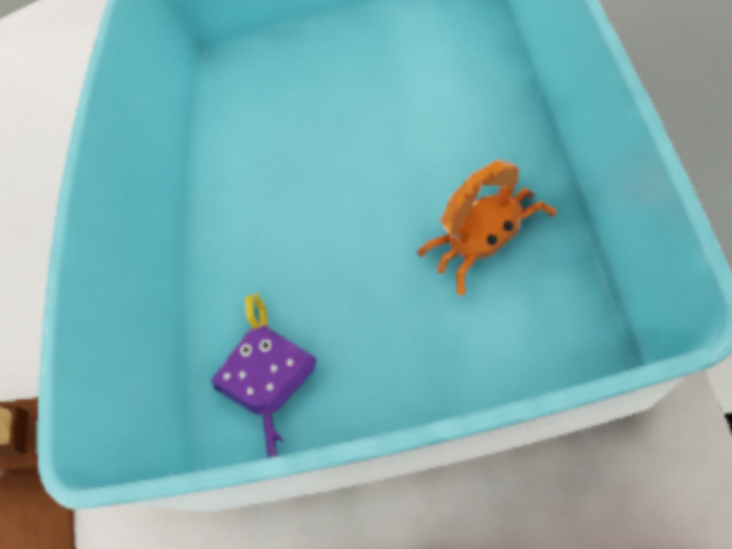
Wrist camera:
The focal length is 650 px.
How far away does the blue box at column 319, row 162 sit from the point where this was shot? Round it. 13 inches
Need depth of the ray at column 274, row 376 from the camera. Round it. 11 inches
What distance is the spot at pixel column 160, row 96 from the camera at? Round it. 13 inches
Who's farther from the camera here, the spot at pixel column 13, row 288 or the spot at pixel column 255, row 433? The spot at pixel column 13, row 288
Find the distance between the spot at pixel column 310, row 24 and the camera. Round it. 16 inches
